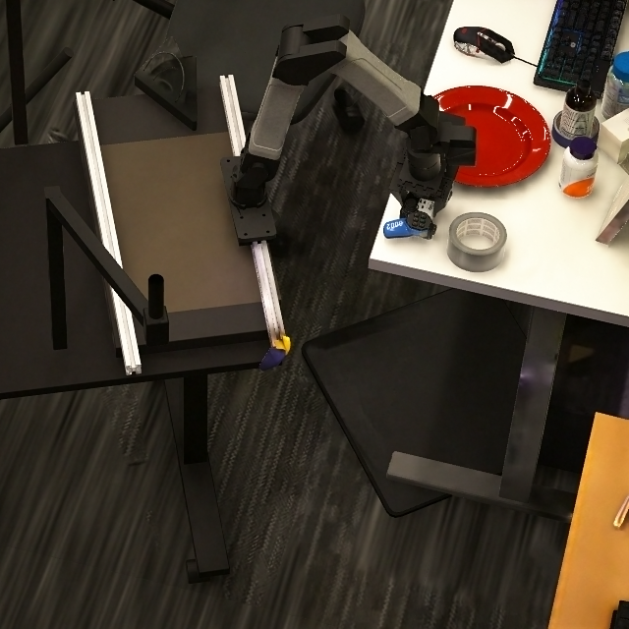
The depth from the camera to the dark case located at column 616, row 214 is 14.5 feet.
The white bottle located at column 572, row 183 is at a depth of 14.9 feet.
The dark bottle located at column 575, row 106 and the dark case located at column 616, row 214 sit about 0.8 feet from each other.
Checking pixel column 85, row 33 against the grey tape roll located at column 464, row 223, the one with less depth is the grey tape roll located at column 464, row 223.
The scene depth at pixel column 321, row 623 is 15.8 feet.
